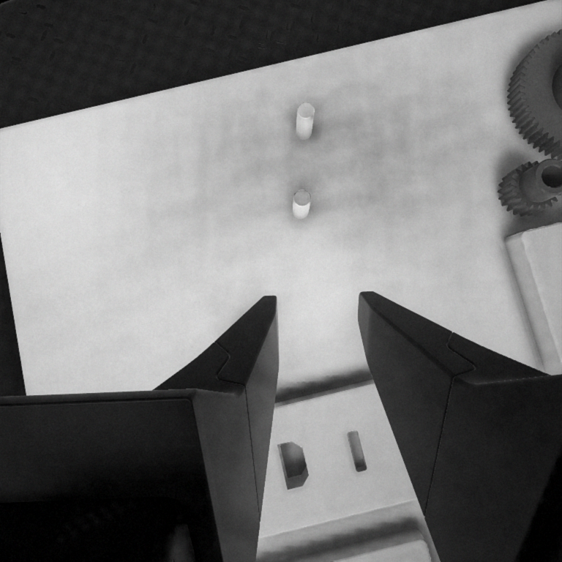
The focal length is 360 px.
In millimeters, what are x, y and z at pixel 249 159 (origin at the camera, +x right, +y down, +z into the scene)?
(-15, -59, 176)

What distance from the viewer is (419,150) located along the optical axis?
175 millimetres

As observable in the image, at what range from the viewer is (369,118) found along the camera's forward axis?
177 mm

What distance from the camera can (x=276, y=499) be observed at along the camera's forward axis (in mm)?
152

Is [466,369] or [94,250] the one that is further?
[94,250]

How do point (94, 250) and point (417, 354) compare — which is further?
point (94, 250)

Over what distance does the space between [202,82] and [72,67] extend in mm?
70

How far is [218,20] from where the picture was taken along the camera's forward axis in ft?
0.617

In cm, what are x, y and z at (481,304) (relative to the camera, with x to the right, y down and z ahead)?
(9.3, 1.1, 16.7)

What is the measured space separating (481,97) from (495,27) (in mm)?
38

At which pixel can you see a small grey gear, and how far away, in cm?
(539, 192), 15.3 cm

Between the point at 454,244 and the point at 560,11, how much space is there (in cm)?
13.2

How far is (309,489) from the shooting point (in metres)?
0.152

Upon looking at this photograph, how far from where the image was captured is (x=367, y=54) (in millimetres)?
181

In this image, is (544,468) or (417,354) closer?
(544,468)

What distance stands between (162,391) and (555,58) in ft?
0.731

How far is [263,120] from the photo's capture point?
0.584 ft

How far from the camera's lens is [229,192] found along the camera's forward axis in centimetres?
17.4
